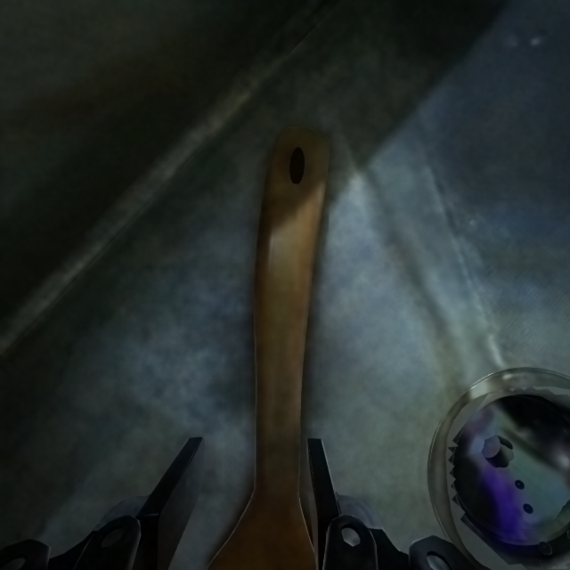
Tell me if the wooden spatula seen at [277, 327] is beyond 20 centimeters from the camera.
no
